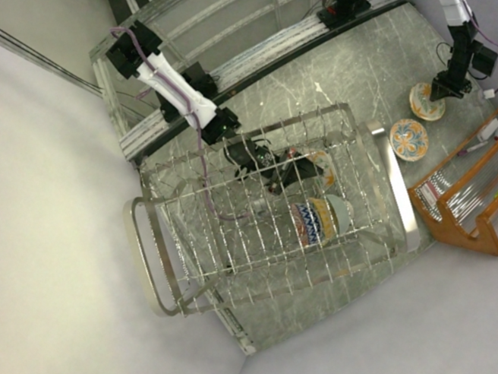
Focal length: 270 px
What's the actual width across the silver metal dish rack at <404, 203>? 25.5 centimetres
So how far away from us is the silver metal dish rack at <404, 203> in this picture? 32.7 centimetres
